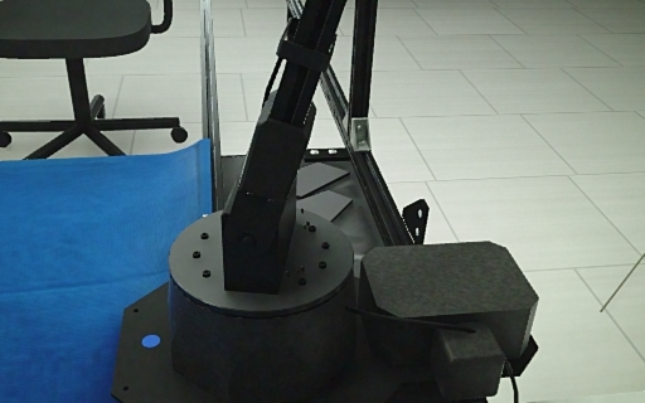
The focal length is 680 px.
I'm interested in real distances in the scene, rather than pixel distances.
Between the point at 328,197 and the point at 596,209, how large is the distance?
1.664 meters

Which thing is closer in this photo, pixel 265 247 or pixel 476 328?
pixel 265 247

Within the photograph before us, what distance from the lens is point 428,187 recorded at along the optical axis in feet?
7.265

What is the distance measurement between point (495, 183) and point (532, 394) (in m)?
0.926

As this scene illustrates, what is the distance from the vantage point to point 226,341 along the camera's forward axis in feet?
1.361

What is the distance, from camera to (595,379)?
4.968 ft

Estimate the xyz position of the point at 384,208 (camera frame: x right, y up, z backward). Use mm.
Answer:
(60, -7, -661)

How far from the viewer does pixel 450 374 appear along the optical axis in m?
0.434

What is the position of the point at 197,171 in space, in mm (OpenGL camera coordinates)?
(-130, 31, -707)

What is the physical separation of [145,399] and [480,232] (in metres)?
1.663

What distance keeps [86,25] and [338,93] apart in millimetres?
1312

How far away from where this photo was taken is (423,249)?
0.518 meters

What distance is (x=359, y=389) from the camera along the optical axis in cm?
45.4

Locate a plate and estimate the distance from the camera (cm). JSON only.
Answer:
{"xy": [320, 175], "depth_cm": 74.4}

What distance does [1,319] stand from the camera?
53.4 centimetres

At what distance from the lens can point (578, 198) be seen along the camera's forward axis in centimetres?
219.2

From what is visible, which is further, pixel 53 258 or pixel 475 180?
pixel 475 180

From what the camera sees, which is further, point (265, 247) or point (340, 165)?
point (340, 165)
